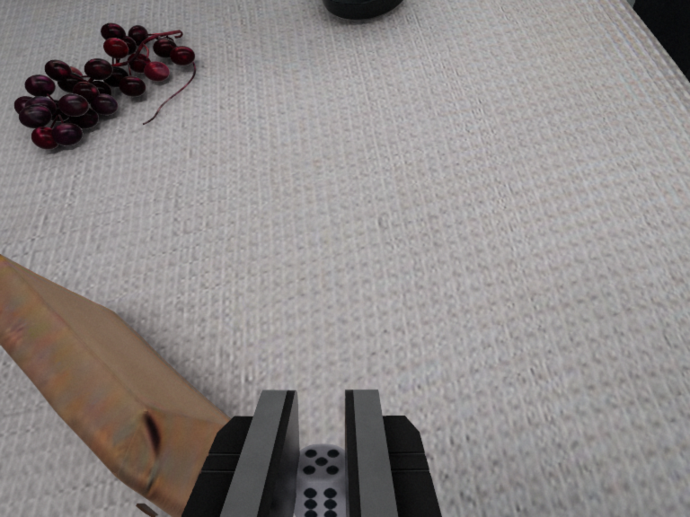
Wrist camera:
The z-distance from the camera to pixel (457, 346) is 10 inches.
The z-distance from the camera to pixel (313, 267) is 12 inches.
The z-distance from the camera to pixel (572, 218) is 11 inches.
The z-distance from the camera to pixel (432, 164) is 13 inches.
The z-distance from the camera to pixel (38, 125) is 15 inches.
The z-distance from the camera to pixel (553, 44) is 14 inches.
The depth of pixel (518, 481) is 9 inches.
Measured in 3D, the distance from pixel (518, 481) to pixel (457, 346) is 3 inches.
